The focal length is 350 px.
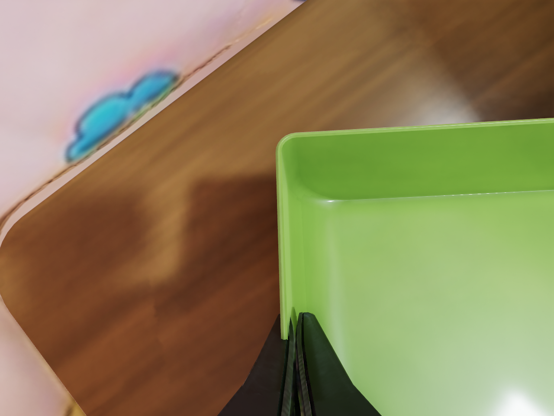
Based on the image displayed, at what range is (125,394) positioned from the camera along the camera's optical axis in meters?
0.200

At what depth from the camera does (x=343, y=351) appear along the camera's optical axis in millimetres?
115

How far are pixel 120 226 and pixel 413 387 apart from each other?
162 mm

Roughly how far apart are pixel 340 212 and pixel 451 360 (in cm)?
6.0

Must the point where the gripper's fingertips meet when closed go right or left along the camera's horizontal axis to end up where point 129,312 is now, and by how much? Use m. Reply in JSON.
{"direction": "left", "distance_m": 0.088}

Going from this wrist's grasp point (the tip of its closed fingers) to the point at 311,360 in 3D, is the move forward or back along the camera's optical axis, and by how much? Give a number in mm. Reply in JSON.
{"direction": "back", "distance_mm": 26}

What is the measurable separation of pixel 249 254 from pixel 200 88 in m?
0.094

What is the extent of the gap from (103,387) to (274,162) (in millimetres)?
160

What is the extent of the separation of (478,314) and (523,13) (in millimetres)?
163

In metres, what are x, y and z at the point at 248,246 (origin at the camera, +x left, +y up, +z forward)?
(0.016, -0.021, 0.193)

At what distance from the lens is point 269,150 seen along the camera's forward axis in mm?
190

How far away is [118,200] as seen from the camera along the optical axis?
0.638 ft

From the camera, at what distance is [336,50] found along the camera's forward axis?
0.186 m

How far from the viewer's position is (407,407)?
109mm

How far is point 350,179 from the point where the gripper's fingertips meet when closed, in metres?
0.055

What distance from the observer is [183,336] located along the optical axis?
197mm

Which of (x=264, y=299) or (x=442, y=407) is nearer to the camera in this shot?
(x=442, y=407)

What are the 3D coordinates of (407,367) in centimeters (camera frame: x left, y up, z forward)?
(-4.2, -5.1, 11.3)

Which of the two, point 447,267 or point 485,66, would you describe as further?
point 485,66

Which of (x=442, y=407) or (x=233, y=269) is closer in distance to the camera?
(x=442, y=407)

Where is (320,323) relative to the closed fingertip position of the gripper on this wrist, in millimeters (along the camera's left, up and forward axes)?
(-10, -3, 17)

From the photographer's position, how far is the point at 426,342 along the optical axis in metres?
0.115

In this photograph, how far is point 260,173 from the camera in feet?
0.626

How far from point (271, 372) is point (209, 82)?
161 mm

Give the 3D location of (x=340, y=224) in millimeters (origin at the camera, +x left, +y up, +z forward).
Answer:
(-23, -6, 130)
